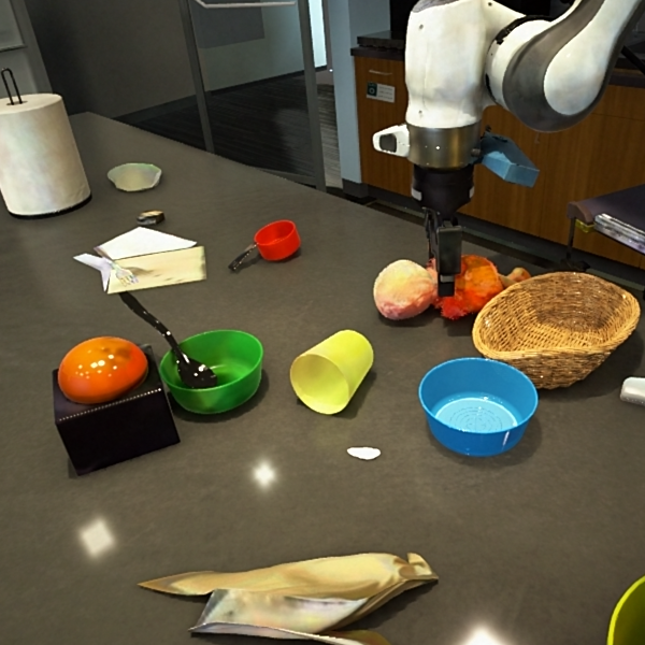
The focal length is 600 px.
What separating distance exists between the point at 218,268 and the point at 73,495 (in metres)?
0.480

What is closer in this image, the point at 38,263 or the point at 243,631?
the point at 243,631

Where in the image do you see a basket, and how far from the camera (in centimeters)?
(599, 290), 76.9 centimeters

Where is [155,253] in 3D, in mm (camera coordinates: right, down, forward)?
(-296, -123, 1085)

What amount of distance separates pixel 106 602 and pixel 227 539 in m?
0.107

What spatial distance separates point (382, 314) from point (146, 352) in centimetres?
32.6

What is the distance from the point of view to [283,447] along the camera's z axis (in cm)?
64.3

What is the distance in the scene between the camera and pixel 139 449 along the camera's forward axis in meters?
0.647

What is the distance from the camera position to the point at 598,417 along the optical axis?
633mm

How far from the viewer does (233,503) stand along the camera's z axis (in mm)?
586

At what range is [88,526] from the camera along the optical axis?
58.2 cm

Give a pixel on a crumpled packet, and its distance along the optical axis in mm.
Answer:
[360,582], 476 mm

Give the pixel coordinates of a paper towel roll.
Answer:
[47, 184]

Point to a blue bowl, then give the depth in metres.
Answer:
(487, 415), 0.649 metres

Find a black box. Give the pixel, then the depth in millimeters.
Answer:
(103,415), 612 millimeters

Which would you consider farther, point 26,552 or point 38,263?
point 38,263

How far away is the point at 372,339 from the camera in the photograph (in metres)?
0.797

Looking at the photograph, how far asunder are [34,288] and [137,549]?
0.605m

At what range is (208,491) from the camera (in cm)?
60.2

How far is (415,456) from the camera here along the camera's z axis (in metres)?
0.613

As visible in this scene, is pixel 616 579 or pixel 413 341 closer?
pixel 616 579

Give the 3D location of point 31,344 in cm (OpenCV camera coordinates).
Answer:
(-40.4, 3.0, 86.3)
